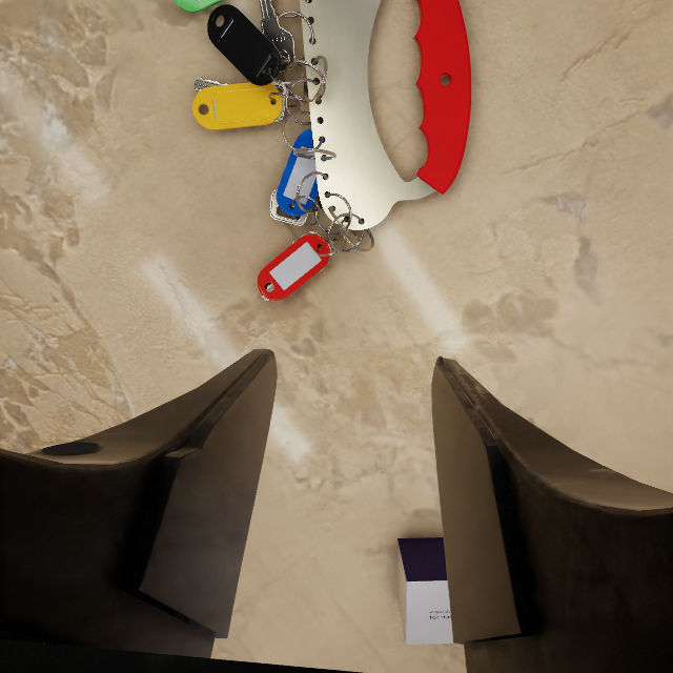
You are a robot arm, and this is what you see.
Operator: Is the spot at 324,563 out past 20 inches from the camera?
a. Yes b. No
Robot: b. No
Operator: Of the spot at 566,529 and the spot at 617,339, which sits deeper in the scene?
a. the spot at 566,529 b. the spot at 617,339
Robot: b. the spot at 617,339
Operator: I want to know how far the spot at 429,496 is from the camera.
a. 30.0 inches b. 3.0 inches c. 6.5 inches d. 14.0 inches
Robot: d. 14.0 inches
